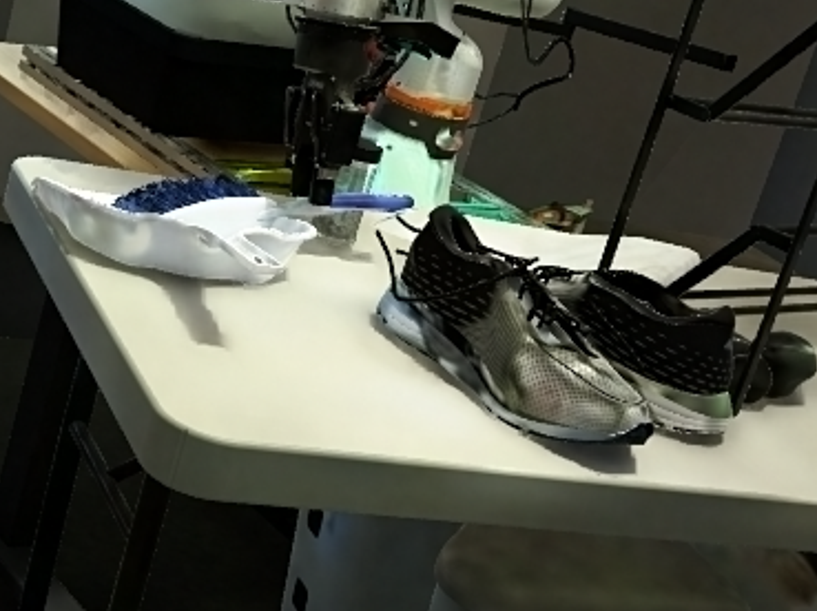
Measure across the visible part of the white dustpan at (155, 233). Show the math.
Actual size ≈ 20.9 cm
Edges: (59, 217), (292, 256)
Size in pixels = √((292 - 59)² + (256 - 217)²) = 236 px
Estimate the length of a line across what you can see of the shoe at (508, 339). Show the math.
Actual size ≈ 10.8 cm
Edges: (469, 388), (549, 290)
Size in pixels = √((549 - 469)² + (388 - 290)²) = 127 px
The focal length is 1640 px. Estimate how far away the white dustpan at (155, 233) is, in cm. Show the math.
Depth = focal length · actual size / size in pixels = 1640 · 20.9 / 236 = 145.2 cm
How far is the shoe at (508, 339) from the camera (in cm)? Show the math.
Depth = focal length · actual size / size in pixels = 1640 · 10.8 / 127 = 139.5 cm
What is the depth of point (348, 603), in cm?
187.9
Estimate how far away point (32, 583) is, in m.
1.64
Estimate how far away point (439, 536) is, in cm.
180.3
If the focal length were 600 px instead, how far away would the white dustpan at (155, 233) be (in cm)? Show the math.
Depth = focal length · actual size / size in pixels = 600 · 20.9 / 236 = 53.1 cm
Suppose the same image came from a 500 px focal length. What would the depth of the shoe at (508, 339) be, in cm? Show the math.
Depth = focal length · actual size / size in pixels = 500 · 10.8 / 127 = 42.5 cm
